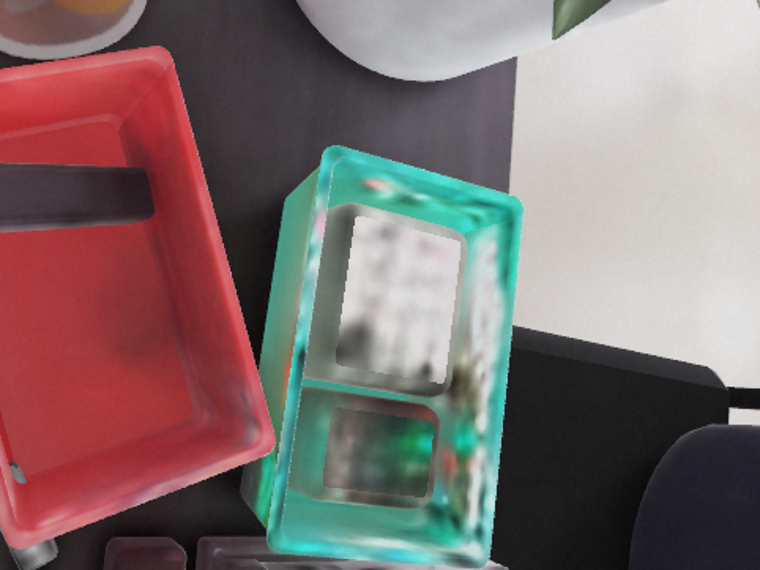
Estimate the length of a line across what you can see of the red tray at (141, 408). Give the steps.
Physical span ≈ 14.5 cm
Opposite edges: (24, 66), (145, 501)
Span in the image = √((145 - 24)² + (501 - 66)²) = 452 px
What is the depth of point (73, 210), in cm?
26.6
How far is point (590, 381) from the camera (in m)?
0.719
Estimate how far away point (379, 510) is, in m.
0.344
